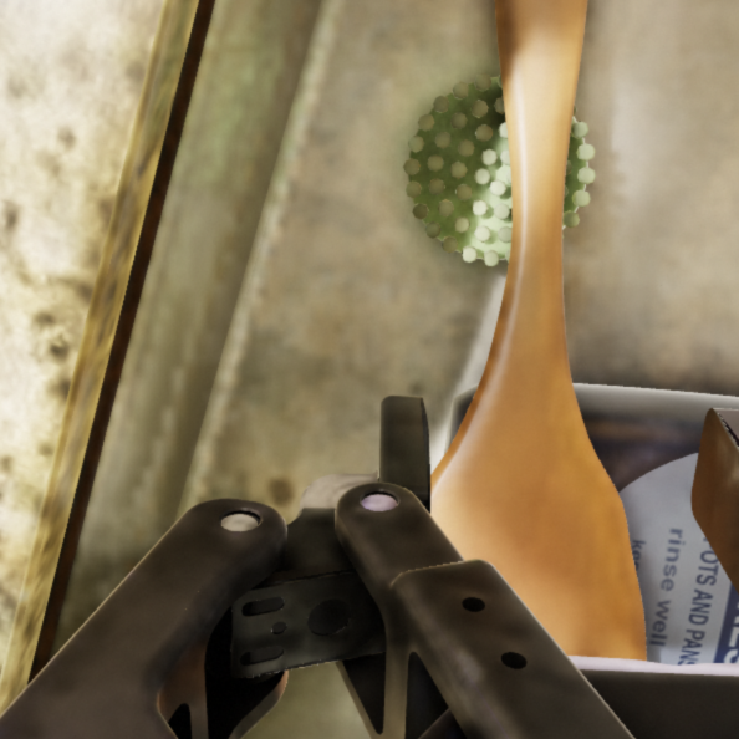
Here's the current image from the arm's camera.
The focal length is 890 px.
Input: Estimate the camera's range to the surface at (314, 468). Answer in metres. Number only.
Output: 0.348
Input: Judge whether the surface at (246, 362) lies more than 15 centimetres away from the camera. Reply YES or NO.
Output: YES
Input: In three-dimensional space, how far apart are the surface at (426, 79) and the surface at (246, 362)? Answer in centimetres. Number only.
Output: 12.2
